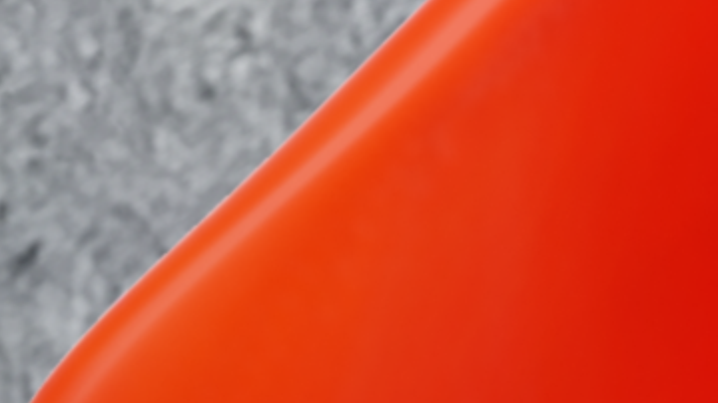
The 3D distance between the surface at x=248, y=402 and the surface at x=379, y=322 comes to 39 millimetres.
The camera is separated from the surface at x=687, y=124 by 894 millimetres.
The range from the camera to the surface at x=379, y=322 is 829 millimetres.
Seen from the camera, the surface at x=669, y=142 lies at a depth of 893 millimetres.
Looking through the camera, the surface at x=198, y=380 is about 791 millimetres away.
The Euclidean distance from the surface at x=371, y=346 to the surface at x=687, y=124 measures 101 millimetres.
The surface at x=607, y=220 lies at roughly 889 millimetres from the camera.
